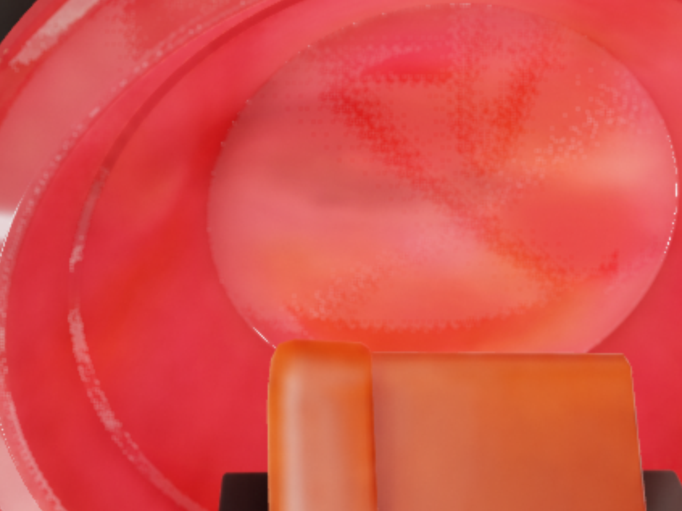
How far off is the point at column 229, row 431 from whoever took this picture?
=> 8.9 inches.
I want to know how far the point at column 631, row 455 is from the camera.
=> 4.8 inches.
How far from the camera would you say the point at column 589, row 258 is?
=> 9.0 inches.
